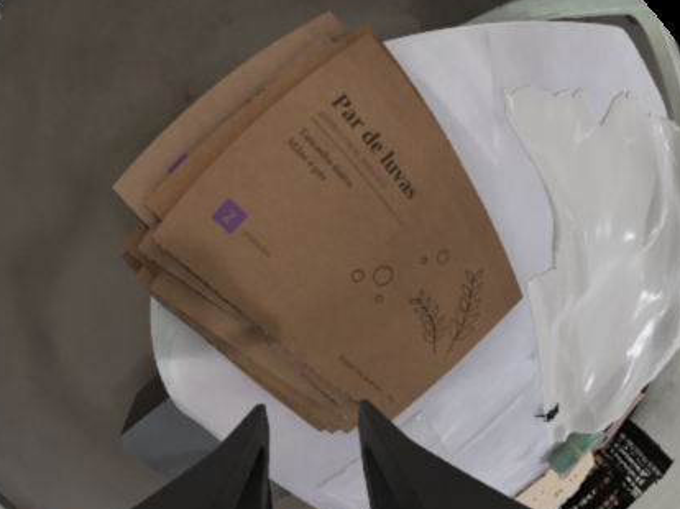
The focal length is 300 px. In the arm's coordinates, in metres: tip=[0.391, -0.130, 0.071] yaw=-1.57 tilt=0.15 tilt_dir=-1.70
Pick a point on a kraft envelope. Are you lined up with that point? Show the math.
Kraft envelope: pixel (163, 256)
Where the gripper would land: (295, 343)
Error right in the picture ≈ -0.057 m
Error up in the picture ≈ 0.050 m
Picture right, in the arm's axes = (cos(yaw), sin(yaw)) = (cos(-1.57), sin(-1.57)) = (0.001, -1.000)
Picture up, in the arm's axes = (-sin(yaw), cos(yaw)) = (1.000, 0.001)
Move = error right · picture right + error up · picture up = -0.057 · (0.001, -1.000) + 0.050 · (1.000, 0.001) = (0.050, 0.057) m
New position = tip + move = (0.391, -0.130) + (0.050, 0.057) = (0.441, -0.073) m
Distance to move = √(0.050² + 0.057²) = 0.076 m
Lined up (within 0.02 m)? 0.076 ≥ 0.02, so no
